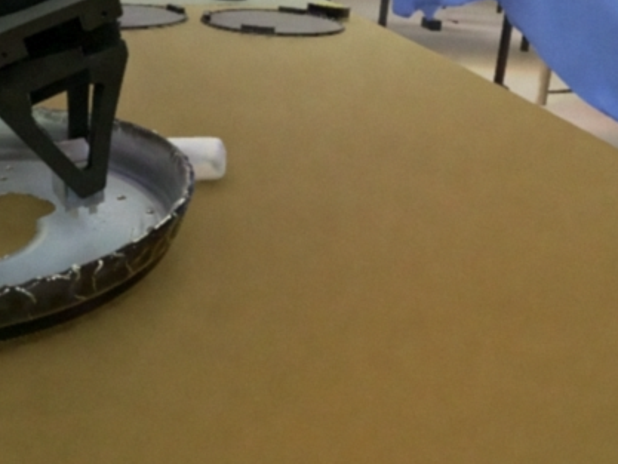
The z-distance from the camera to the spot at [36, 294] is 25.5 cm.
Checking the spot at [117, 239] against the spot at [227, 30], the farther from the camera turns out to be the spot at [227, 30].
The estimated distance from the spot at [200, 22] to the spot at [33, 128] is 68.4 cm.
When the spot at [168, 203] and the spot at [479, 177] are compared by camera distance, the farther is the spot at [479, 177].
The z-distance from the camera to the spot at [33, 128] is 29.9 cm.
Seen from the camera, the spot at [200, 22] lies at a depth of 93.9 cm.
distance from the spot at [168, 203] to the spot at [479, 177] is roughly 21.6 cm
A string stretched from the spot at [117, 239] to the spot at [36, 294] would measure 10.4 cm.
